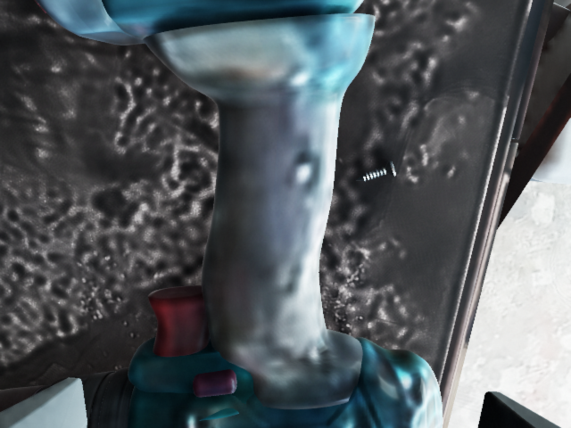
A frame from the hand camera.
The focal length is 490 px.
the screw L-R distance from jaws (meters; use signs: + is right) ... +0.040
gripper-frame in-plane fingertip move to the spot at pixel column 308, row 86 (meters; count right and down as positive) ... [+0.007, -0.065]
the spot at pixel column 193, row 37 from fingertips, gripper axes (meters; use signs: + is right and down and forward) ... [-0.025, -0.078, +0.052]
